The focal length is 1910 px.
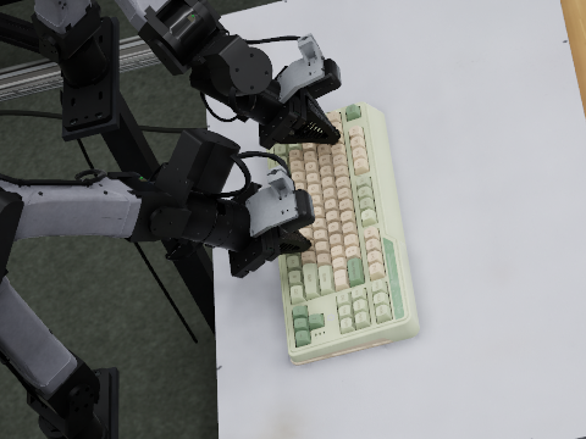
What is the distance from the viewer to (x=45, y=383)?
7.108 ft

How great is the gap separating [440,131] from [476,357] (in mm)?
361

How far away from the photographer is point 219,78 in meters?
2.292

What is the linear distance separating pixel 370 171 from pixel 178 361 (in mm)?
930

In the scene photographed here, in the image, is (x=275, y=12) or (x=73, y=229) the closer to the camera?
(x=73, y=229)

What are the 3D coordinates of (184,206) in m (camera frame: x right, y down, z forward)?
(-0.124, -0.015, 2.194)

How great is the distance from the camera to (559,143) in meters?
2.397

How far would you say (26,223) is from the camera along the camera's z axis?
2031mm

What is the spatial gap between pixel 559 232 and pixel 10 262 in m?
1.452

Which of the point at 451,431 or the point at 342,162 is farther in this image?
the point at 342,162

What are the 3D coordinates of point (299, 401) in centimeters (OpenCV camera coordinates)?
(0.8, 21.6, 226.8)

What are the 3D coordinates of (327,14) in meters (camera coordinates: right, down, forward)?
(0.048, -0.285, 2.653)

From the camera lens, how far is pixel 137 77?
12.136ft

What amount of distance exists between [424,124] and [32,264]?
120.6cm

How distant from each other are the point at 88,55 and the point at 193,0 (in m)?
0.361

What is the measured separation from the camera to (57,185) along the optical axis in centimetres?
208.1

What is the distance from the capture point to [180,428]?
315.9cm

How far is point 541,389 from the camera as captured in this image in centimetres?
218.2

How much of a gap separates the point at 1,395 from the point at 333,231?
44.44 inches

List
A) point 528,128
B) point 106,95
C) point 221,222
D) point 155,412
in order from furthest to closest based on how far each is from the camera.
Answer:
point 155,412, point 106,95, point 528,128, point 221,222

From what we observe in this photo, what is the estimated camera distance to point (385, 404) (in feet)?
7.320

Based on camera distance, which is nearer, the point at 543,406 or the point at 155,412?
the point at 543,406

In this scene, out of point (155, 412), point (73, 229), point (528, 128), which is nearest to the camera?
point (73, 229)
